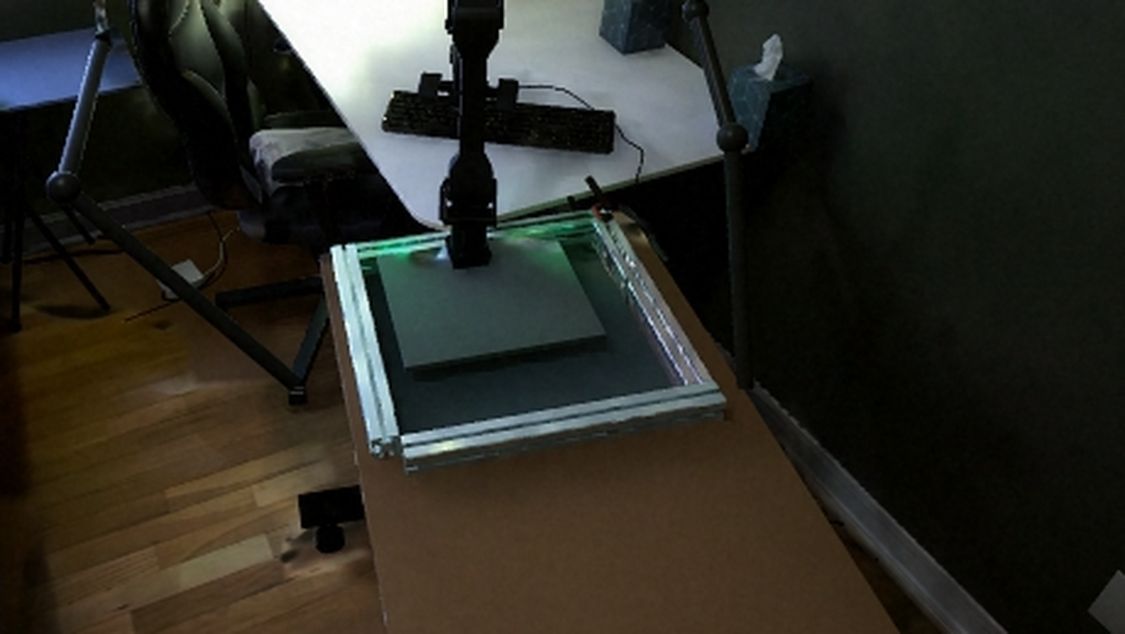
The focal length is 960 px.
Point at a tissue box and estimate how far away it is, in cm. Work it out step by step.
Pixel: (622, 23)
Edges: (601, 14), (669, 26)
Apparent size = sqrt((669 - 601)^2 + (26 - 14)^2) = 69 px
True size ≈ 15.4 cm
Distance = focal length * true size / apparent size = 960 * 15.4 / 69 = 214.3 cm
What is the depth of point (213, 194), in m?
1.993
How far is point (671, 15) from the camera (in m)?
2.182
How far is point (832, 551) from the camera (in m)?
1.145
